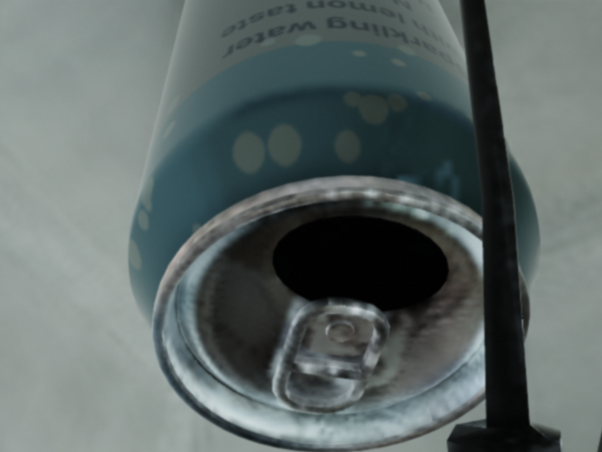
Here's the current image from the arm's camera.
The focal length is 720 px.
Question: Is the spot at (227, 38) more remote from the camera than the spot at (551, 178)? Yes or no?
Answer: No.

Question: For my depth test, please say which of the spot at (197, 42) and the spot at (108, 169) is the farther object.
Answer: spot at (108, 169)

Question: Range to the spot at (83, 275)? [centimetres] Digits only.
Answer: 25.0

Question: What distance separates the spot at (311, 254) from the camera? [centimetres] Digits only.
Answer: 9.9

